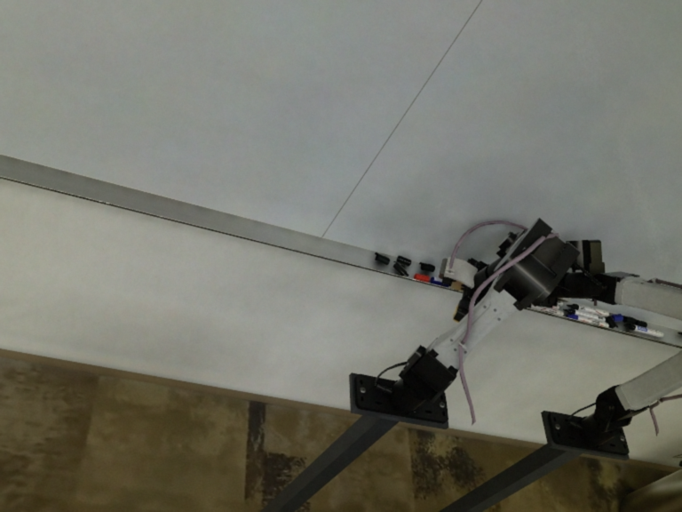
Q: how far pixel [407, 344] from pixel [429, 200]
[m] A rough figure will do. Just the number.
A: 0.6
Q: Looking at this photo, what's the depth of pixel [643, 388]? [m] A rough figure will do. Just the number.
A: 1.4
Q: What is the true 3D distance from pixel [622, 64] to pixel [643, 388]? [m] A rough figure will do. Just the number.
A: 0.6
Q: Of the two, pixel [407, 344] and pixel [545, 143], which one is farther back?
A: pixel [407, 344]
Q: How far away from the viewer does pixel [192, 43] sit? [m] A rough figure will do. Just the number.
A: 1.2
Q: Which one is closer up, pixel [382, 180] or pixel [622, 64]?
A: pixel [622, 64]
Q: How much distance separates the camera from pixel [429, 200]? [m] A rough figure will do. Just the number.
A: 1.5
